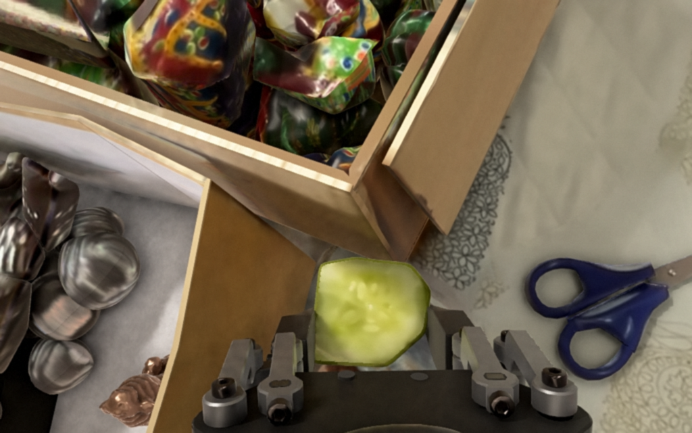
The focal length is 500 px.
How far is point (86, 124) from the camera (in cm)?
22.5
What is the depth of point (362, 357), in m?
0.204
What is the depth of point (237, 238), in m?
0.227
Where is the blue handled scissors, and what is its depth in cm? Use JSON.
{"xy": [601, 280], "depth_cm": 28.5}
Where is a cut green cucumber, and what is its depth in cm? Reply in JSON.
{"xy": [372, 314], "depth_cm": 21.2}
